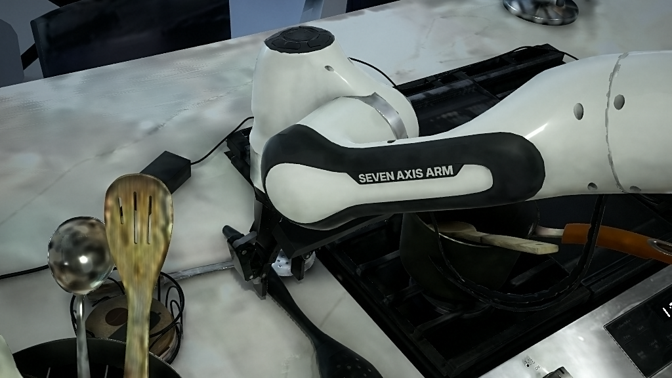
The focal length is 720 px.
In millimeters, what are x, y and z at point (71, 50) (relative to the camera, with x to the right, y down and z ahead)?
(-538, -282, 1471)

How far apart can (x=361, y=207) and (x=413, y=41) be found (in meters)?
0.994

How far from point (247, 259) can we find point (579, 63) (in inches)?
17.62

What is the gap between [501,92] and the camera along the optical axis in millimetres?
1432

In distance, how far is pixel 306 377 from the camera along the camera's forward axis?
2.814 feet

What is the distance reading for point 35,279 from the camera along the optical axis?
0.930 m

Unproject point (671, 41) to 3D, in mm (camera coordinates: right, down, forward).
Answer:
(777, -342, 1678)

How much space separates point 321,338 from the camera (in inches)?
34.15

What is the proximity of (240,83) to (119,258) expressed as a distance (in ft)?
2.399

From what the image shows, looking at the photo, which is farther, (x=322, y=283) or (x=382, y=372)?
(x=322, y=283)

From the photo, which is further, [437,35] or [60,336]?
[437,35]

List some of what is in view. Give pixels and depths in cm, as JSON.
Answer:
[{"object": "black spoon", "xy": [276, 289], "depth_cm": 93.0}, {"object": "steel skimmer", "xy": [228, 264], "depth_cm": 97.6}, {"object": "wooden spatula", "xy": [131, 266], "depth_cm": 66.3}, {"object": "wooden cooking spoon", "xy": [539, 248], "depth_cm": 75.7}, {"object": "steel ladle", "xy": [88, 245], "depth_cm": 71.5}, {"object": "stove grate", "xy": [505, 338], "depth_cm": 89.4}]

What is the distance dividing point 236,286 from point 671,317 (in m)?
0.602

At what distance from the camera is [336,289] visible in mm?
971

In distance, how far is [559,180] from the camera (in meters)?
0.558

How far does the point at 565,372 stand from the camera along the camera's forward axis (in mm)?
858

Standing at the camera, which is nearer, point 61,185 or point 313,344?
point 313,344

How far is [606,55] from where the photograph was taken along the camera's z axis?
1.849ft
